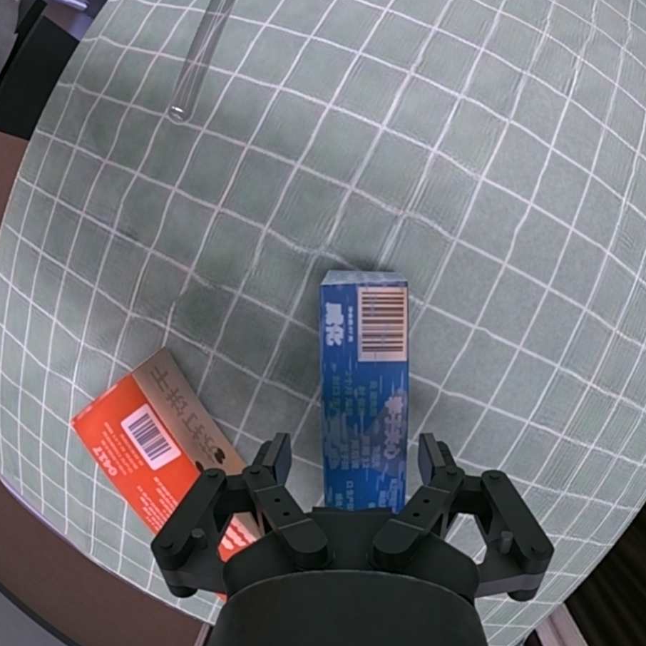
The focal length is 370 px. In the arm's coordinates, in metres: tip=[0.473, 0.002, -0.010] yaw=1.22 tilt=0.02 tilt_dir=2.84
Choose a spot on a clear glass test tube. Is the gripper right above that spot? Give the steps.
Clear glass test tube: pixel (212, 28)
Going straight down, the gripper lands at: (355, 412)
Offset right in the picture ≈ -0.104 m
Offset up in the picture ≈ 0.273 m
Picture right, in the arm's axes = (cos(yaw), sin(yaw)) = (cos(1.22), sin(1.22)) = (0.344, 0.939)
Picture up, in the arm's axes = (-sin(yaw), cos(yaw)) = (-0.939, 0.344)
Move = offset right · picture right + offset up · picture up = -0.104 · (0.344, 0.939) + 0.273 · (-0.939, 0.344) = (-0.292, -0.004) m
New position = tip + move = (0.473, 0.002) + (-0.292, -0.004) = (0.181, -0.002) m
Length of the move = √((-0.292)² + (-0.004)²) = 0.292 m
Lined up (within 0.02 m)? 0.292 ≥ 0.02, so no
